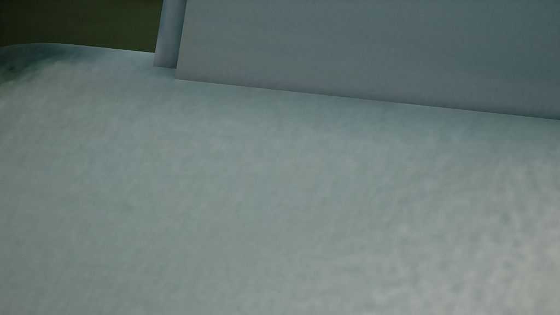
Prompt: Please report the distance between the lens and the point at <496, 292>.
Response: It's 851 mm away.

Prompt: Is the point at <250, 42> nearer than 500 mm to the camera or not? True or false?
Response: False.

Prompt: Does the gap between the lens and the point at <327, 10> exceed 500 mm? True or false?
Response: True.

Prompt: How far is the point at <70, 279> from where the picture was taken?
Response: 855 mm.

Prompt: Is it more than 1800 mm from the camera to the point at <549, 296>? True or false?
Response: False.

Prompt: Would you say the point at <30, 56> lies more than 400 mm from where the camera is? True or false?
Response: True.

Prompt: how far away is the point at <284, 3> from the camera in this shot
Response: Around 1040 mm.

